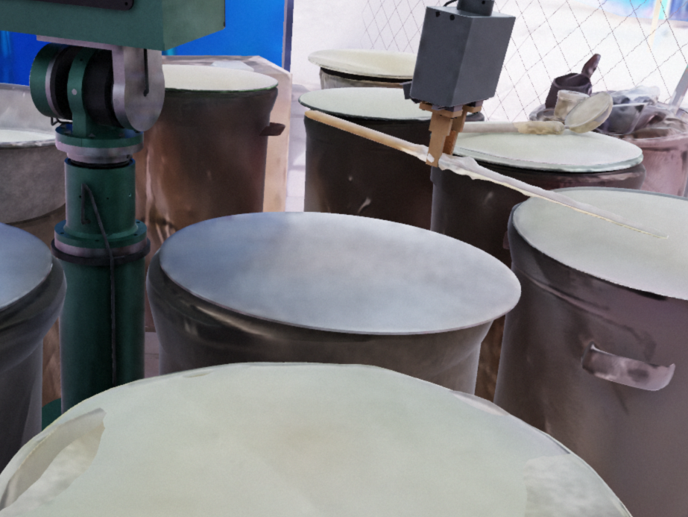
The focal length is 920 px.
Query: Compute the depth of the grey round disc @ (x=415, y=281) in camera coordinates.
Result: 0.955 m
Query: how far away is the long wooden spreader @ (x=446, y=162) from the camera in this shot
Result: 0.952 m
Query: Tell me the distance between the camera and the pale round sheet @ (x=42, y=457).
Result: 0.599 m
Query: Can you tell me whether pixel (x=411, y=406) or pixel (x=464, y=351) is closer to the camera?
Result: Pixel (x=411, y=406)
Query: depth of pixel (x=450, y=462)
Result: 0.640 m
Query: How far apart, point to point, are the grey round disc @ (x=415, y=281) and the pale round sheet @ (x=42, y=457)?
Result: 0.460 m
